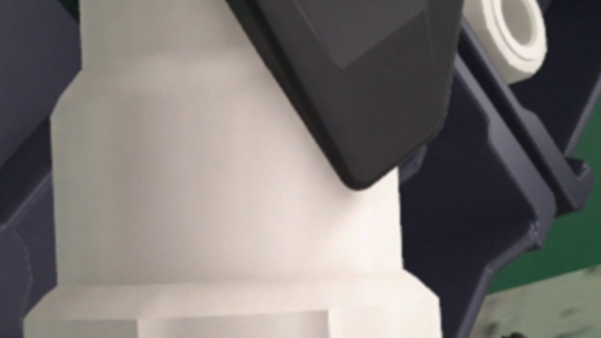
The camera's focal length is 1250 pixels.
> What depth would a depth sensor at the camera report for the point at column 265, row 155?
4.7 inches, roughly.
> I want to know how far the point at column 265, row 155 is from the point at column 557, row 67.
It's about 19.5 inches.
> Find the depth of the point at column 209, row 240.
Roughly 4.6 inches.
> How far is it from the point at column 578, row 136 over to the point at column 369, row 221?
16.3 inches or so.
